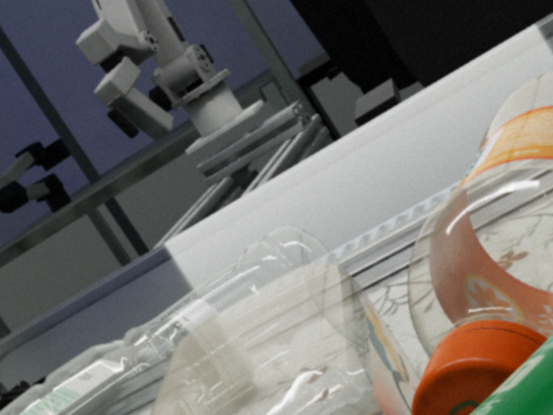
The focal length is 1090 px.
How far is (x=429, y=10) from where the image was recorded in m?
1.97

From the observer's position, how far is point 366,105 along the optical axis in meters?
1.75

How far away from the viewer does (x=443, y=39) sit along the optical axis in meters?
1.97

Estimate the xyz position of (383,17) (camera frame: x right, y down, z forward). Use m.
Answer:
(0.191, -0.341, 1.980)

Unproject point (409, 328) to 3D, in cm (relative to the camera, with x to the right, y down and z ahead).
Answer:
(4.9, 4.4, 39.9)

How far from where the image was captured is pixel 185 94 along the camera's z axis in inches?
52.67

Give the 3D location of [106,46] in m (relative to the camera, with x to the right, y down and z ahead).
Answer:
(-0.180, -0.170, 1.146)

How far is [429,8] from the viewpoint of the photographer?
1.97 meters

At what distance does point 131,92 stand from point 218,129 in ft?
0.61

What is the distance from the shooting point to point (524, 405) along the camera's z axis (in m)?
0.14

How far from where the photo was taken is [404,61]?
1980mm

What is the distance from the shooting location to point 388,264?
502 mm

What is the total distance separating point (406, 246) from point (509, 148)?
0.804ft

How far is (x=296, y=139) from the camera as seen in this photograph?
49.21 inches
